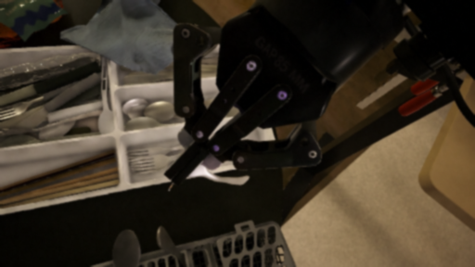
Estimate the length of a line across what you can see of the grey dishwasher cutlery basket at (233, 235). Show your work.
Real size ≈ 13.5 cm
Edge pixels: (186, 243), (286, 243)
Apparent size = 286 - 186 = 100 px
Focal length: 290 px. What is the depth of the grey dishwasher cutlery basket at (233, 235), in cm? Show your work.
Distance = focal length × real size / apparent size = 290 × 13.5 / 100 = 39.1 cm
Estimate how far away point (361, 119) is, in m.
1.606
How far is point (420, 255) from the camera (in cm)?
136.8
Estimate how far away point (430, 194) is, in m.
0.358
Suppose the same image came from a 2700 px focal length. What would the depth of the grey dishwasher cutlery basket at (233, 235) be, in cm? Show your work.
Distance = focal length × real size / apparent size = 2700 × 13.5 / 100 = 364.5 cm
